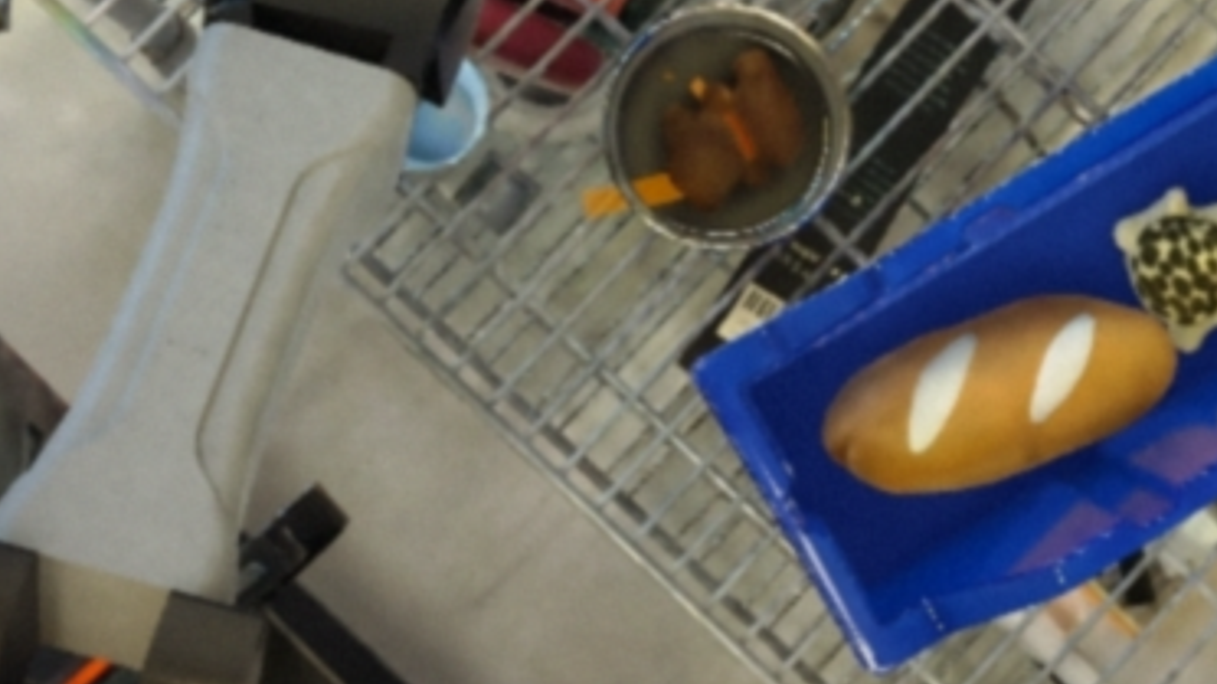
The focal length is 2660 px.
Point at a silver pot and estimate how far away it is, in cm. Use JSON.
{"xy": [636, 122], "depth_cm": 107.7}
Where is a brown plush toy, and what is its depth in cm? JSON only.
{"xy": [747, 135], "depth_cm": 106.5}
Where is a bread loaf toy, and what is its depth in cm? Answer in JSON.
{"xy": [1005, 384], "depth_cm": 102.6}
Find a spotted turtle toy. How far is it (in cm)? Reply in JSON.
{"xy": [1208, 243], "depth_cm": 106.2}
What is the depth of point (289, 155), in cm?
76.6
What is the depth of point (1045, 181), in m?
0.963
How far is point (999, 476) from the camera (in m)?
1.040
